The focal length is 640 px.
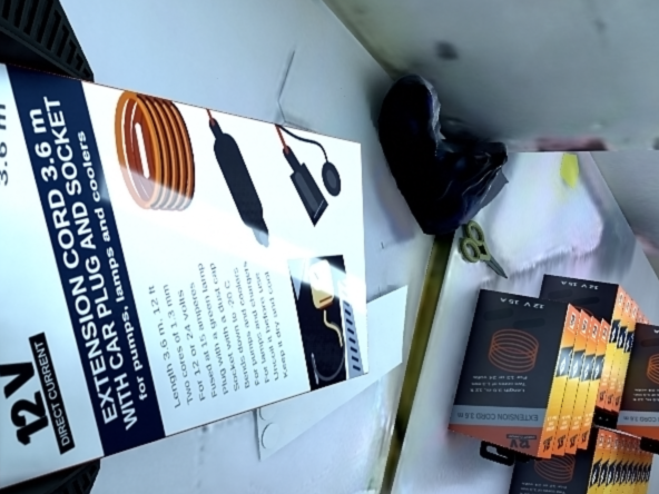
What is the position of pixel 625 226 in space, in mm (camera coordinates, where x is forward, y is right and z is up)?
(1292, 592, 41)

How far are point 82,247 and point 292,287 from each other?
0.087m

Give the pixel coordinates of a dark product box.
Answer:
(489, 393)

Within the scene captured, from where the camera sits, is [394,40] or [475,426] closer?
[394,40]

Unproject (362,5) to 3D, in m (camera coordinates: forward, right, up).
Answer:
(0.493, 0.025, 0.186)

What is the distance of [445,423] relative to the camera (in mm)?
709

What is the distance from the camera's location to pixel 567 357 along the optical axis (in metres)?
0.698

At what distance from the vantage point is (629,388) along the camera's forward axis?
37.61 inches

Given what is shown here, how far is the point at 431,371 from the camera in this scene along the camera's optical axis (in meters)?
0.665

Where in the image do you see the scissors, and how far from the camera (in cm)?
(488, 260), 74.1 cm

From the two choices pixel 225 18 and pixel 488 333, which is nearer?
pixel 225 18

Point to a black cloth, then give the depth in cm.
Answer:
[407,132], 57.5 cm

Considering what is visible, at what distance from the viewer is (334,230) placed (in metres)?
0.260

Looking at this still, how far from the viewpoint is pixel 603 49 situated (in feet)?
1.559

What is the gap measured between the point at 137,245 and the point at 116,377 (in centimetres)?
3.7

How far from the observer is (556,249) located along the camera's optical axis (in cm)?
95.2

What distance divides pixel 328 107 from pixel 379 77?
8.3 cm

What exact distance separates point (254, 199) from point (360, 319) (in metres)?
0.081

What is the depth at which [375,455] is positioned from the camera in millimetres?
619

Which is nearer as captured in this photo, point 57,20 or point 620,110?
point 57,20
